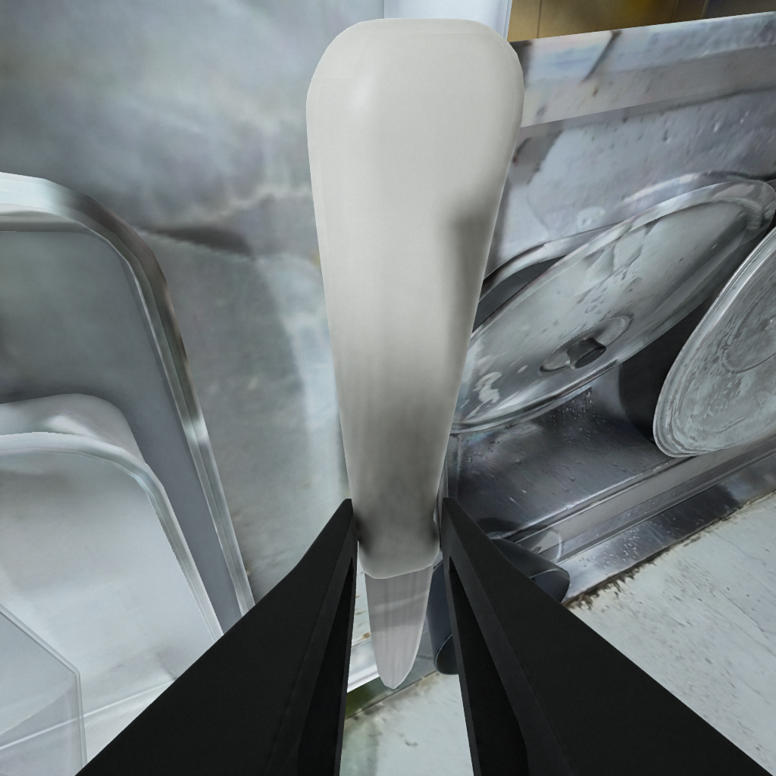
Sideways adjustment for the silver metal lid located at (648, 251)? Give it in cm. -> right by 16.9
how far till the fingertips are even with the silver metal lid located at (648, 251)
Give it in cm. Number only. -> 18.7
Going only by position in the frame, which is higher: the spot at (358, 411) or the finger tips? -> the spot at (358, 411)
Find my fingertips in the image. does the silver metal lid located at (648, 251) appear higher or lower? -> higher
